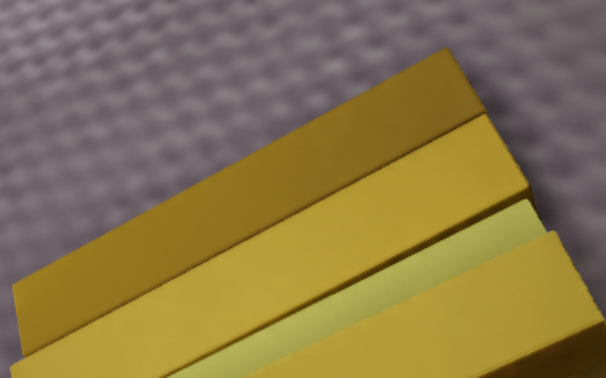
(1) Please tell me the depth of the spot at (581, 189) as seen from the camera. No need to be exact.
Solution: About 15 cm.
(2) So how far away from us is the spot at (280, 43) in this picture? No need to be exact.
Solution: About 20 cm.
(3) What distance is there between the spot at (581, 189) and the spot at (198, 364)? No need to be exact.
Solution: About 8 cm.
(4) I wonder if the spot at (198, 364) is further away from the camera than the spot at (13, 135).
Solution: No.
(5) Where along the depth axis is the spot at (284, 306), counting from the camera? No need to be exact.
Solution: About 15 cm.
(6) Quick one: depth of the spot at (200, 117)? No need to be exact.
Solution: About 20 cm.
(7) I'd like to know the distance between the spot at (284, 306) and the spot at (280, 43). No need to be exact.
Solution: About 7 cm.
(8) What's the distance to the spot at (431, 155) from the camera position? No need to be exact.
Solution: About 15 cm.
